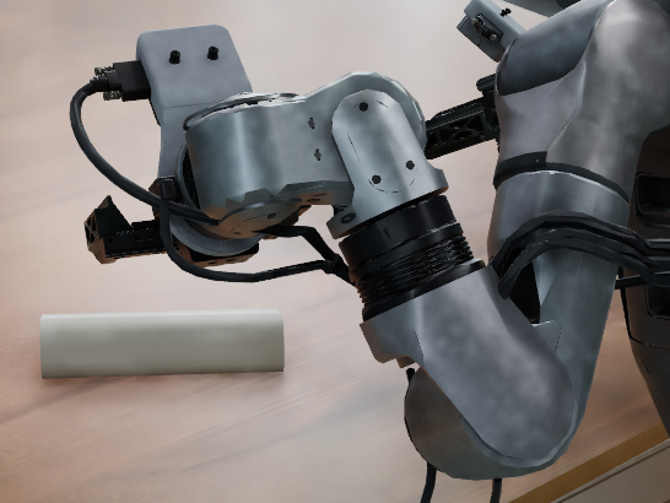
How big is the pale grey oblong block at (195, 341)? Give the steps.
True size ≈ 16.5 cm
Edges: (40, 346), (284, 339)
Size in the image = √((284 - 40)² + (346 - 339)²) = 244 px
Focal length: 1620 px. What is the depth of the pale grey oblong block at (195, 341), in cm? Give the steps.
Depth = focal length · true size / size in the image = 1620 · 16.5 / 244 = 109.5 cm
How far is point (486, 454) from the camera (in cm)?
73.4
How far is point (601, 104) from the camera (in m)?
0.78
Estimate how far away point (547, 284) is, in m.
0.76
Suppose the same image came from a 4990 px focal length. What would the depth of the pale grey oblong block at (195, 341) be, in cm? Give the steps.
Depth = focal length · true size / size in the image = 4990 · 16.5 / 244 = 337.4 cm
